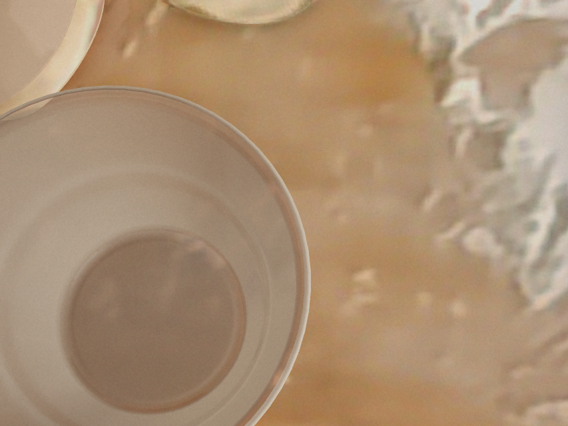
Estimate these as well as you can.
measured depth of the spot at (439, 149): 9.0 in.
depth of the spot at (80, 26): 9.0 in.
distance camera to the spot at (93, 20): 9.1 in.
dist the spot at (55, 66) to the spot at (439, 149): 4.4 in.
